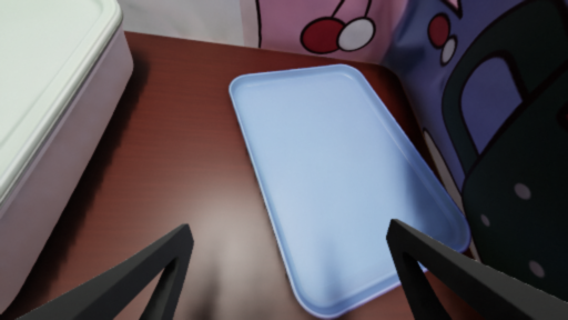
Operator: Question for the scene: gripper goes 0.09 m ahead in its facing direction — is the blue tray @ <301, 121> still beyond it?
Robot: yes
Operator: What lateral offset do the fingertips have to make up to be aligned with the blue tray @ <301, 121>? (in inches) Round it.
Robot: 1 in right
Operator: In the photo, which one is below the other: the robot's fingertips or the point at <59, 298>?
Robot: the point at <59, 298>
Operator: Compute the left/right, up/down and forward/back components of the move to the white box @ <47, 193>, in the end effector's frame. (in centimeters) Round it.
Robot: 19 cm left, 2 cm down, 6 cm forward
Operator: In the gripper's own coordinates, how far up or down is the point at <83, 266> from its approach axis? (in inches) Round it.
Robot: 3 in down
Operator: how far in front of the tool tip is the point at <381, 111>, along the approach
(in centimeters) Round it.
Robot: 24 cm
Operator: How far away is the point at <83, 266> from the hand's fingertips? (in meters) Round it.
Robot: 0.20 m
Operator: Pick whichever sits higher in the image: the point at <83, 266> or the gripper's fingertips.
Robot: the gripper's fingertips
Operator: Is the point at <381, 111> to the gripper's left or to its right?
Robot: right
